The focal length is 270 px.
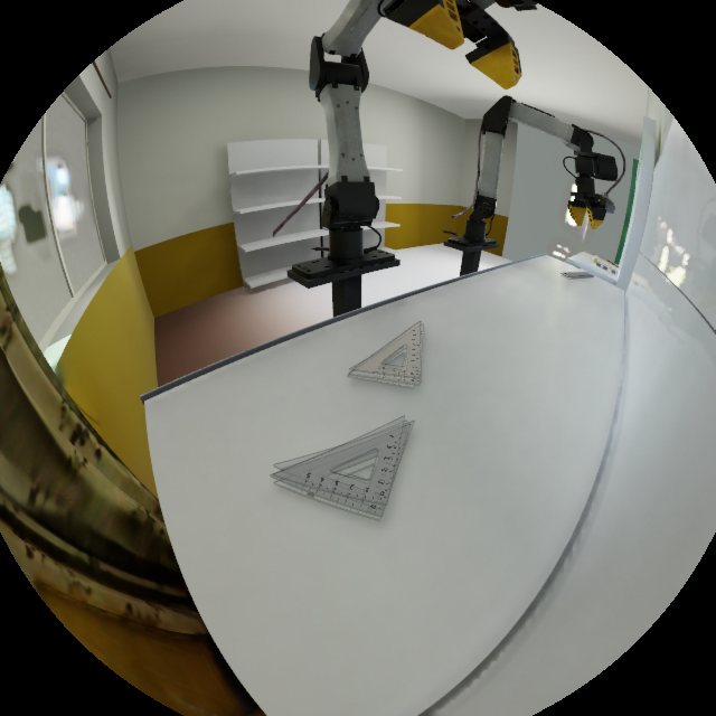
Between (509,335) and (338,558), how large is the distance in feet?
1.096

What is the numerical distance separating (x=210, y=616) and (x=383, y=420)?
19.6 cm

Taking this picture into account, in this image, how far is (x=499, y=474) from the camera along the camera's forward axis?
17.5cm

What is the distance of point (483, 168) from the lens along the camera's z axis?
57.2cm

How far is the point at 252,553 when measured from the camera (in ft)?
0.427

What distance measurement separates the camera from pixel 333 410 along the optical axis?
231 millimetres

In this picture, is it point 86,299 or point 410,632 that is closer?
point 410,632

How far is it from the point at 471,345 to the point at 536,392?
9.9 centimetres

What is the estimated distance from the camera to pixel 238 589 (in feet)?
0.359

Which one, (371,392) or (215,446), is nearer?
(215,446)

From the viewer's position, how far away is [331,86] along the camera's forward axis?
0.946ft

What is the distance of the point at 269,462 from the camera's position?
186 millimetres

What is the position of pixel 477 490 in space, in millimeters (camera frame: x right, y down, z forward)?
(84, 94, 166)

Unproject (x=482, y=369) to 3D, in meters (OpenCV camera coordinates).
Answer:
(0.135, 0.013, 0.275)

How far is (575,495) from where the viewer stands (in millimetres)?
149

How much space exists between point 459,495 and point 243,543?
0.147 m

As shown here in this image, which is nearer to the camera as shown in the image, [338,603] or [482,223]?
[338,603]
